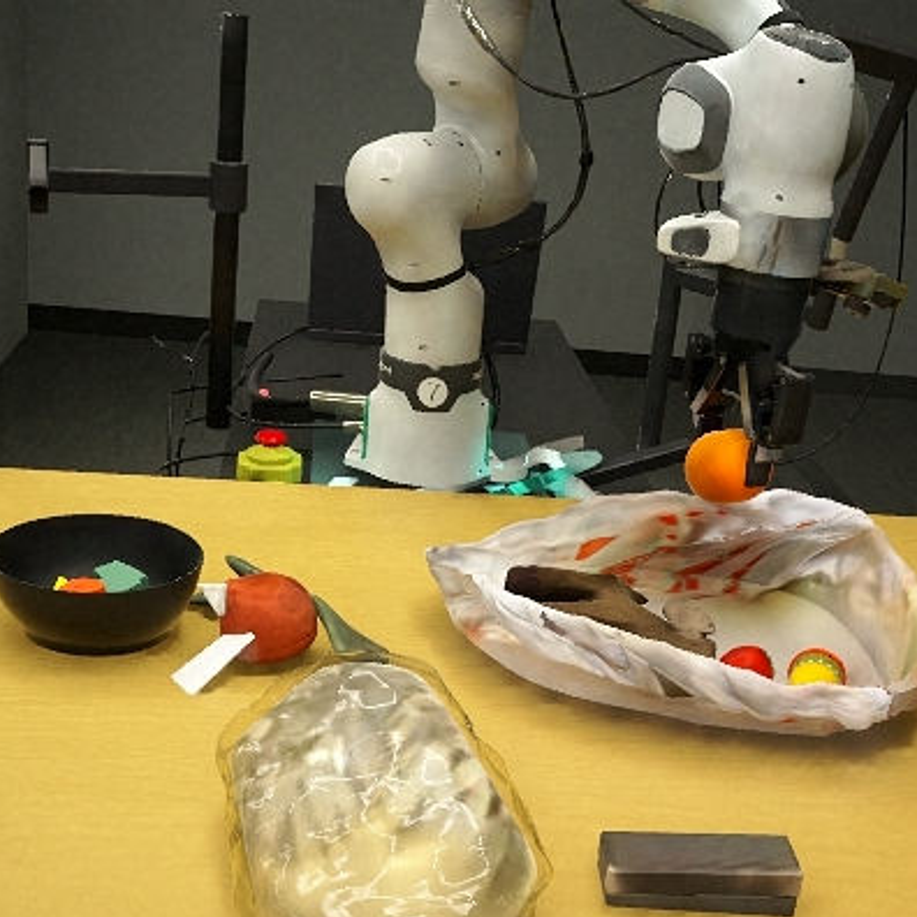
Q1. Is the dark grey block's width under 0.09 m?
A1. Yes.

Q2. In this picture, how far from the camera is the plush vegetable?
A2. 1.19 m.

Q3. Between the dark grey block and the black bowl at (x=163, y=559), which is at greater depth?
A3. The black bowl.

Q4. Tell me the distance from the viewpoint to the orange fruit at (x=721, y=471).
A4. 1.25 m.

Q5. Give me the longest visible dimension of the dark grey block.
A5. 0.13 m.

